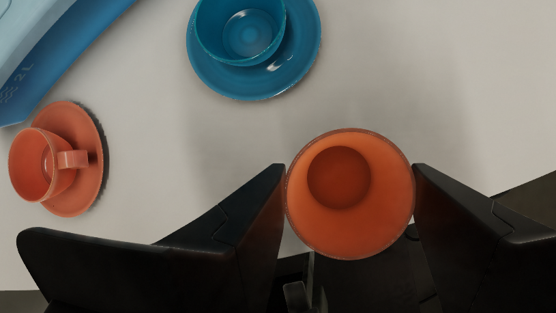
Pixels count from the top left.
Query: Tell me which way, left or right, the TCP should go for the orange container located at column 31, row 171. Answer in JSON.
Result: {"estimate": "left"}
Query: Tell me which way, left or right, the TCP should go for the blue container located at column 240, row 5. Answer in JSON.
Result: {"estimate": "left"}
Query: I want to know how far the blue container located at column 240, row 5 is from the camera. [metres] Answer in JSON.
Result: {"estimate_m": 0.230}
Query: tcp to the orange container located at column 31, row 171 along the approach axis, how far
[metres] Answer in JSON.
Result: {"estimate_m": 0.093}
